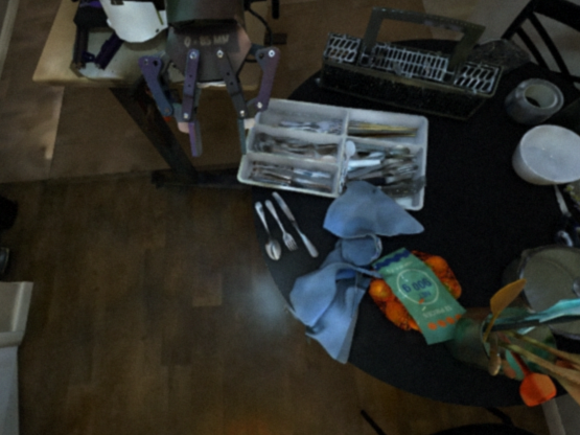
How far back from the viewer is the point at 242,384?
55.34 inches

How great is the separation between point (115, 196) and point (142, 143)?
1.156 ft

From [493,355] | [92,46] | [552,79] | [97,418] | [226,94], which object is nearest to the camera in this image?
[493,355]

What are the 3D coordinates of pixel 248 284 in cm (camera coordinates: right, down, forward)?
(-21.7, 33.7, 153.6)

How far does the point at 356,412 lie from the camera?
1393 millimetres

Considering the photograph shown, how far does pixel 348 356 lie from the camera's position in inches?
30.73

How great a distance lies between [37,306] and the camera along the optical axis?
1.469 meters

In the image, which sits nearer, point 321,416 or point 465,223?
point 465,223

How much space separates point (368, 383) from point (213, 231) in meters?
1.014

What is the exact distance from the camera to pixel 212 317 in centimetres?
148.5

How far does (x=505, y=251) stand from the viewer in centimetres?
86.8

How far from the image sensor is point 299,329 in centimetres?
148.3

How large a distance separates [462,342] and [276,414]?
990 mm

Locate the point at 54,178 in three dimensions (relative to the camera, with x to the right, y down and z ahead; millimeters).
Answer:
(-1400, -233, 1677)

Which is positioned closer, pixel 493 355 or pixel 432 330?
pixel 493 355

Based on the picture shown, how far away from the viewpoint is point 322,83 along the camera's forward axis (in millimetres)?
985

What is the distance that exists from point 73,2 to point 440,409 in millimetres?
2081

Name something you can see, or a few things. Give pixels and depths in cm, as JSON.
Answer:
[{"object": "light blue towel", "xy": [335, 321], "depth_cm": 78.0}, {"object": "cutlery tray", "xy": [415, 146], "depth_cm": 90.5}, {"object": "white bowl", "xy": [553, 153], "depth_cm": 93.4}, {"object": "grey dishwasher cutlery basket", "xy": [364, 61], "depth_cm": 93.2}]
